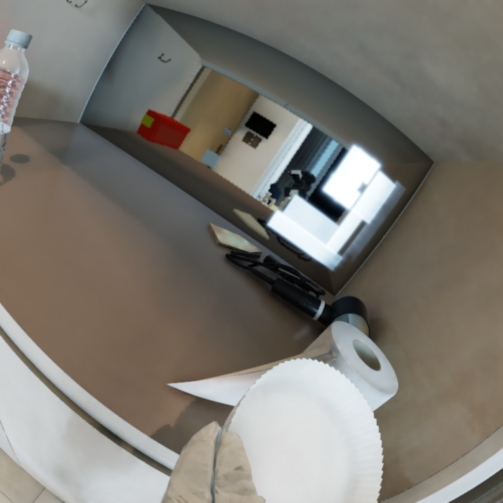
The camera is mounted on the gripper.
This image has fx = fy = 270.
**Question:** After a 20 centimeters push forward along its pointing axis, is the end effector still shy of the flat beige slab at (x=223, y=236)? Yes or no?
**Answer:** Yes.

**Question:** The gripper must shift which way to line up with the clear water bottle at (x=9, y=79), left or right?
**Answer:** Left.

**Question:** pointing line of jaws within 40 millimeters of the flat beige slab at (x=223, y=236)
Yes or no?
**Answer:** Yes.

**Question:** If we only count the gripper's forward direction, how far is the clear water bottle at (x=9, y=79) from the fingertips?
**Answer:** Around 0.126 meters.

